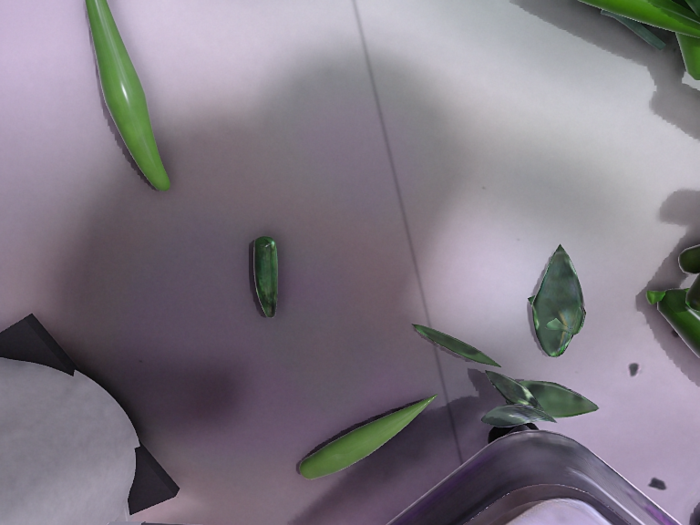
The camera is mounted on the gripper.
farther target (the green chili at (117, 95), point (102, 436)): point (102, 436)
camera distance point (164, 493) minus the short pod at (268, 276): 8.1 cm
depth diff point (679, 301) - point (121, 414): -8.2 cm
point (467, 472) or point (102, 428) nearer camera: point (467, 472)
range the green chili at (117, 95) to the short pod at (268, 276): 12.8 cm
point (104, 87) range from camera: 27.9 cm
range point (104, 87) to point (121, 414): 22.5 cm
